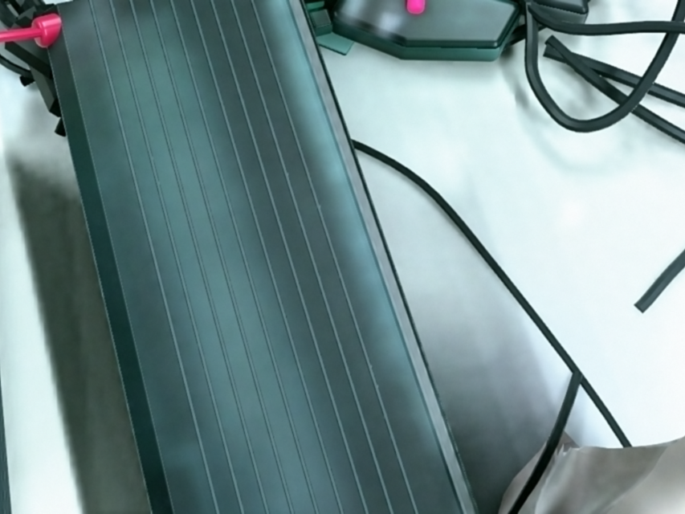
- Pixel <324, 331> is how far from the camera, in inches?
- 22 inches
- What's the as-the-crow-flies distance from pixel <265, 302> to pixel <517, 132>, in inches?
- 6 inches
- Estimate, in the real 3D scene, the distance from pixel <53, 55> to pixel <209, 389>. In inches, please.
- 6 inches
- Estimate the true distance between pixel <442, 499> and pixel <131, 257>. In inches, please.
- 5 inches
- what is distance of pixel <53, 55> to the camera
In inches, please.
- 24 inches
